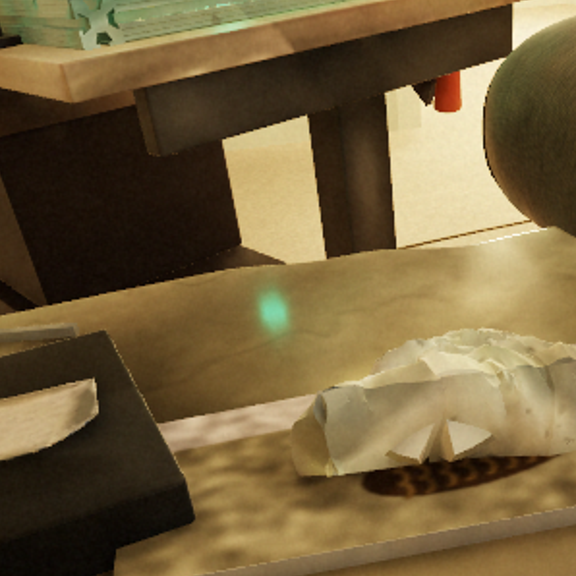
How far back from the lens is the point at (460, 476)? 27.5 cm
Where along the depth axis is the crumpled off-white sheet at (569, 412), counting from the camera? 27.0 cm
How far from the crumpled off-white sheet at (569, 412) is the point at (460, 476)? 4.9 cm
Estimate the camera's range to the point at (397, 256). 52.3 cm
